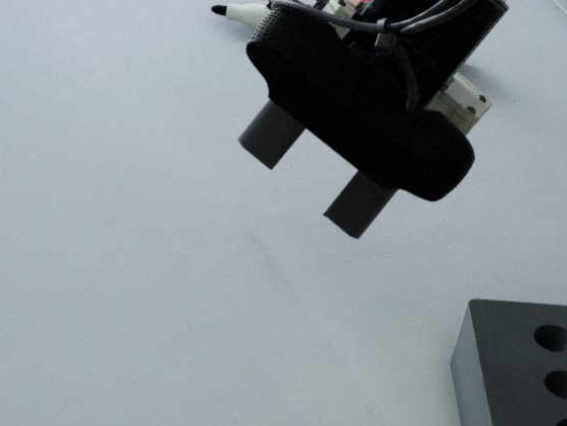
depth at the spot at (29, 331)	864 mm
range offset the spot at (115, 152) behind the spot at (440, 68)	179 mm
nearest to cam (the spot at (545, 364)|the spot at (558, 55))	the spot at (545, 364)
